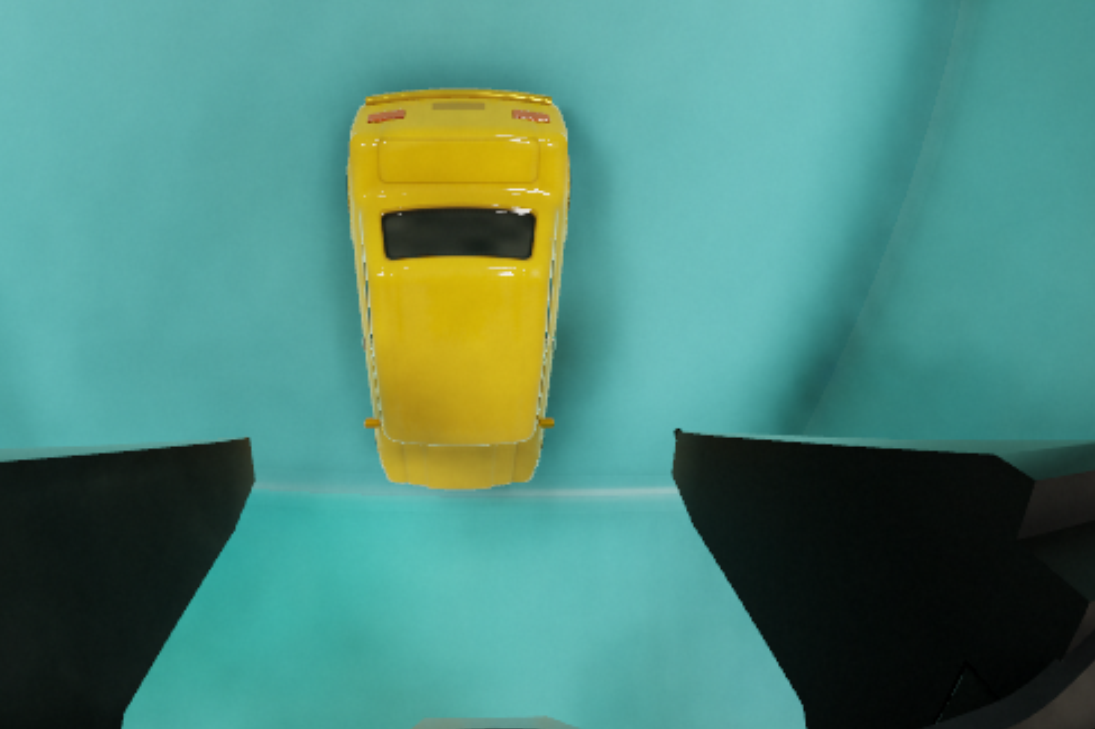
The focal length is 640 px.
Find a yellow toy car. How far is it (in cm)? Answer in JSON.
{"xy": [438, 330], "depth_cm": 11.7}
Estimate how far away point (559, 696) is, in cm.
16.0
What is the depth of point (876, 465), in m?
0.062
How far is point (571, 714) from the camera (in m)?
0.156
